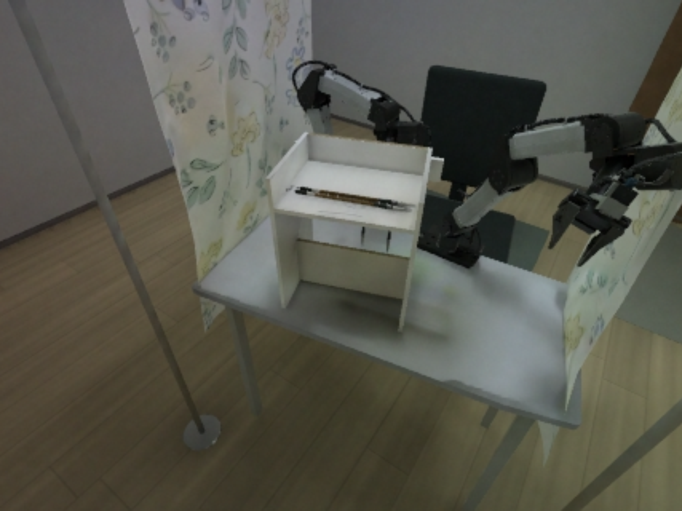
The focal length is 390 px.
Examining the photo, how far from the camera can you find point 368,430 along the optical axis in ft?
5.086

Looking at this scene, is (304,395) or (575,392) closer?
(575,392)

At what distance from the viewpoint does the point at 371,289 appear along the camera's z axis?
42.44 inches

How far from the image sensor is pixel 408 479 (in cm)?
141.2

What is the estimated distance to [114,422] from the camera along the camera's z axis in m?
1.568

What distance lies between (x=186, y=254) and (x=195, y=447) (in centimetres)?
118.4

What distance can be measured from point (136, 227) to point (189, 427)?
58.44 inches

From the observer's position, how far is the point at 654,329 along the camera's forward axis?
195.5cm

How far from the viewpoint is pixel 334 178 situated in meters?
0.948

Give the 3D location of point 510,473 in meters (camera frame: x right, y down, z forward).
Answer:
(0.625, 0.802, 1.430)

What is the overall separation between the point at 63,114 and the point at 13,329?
1675mm

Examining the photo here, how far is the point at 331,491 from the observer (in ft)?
4.539

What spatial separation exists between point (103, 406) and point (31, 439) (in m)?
0.241

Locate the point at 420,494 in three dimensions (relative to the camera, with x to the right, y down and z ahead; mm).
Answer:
(282, 839, 1376)

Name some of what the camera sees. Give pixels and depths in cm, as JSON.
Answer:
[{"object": "white box", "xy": [315, 158], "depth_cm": 100.9}]

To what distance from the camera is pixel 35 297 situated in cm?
206.6

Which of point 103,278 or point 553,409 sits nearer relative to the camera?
point 553,409

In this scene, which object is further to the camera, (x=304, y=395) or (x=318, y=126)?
(x=304, y=395)
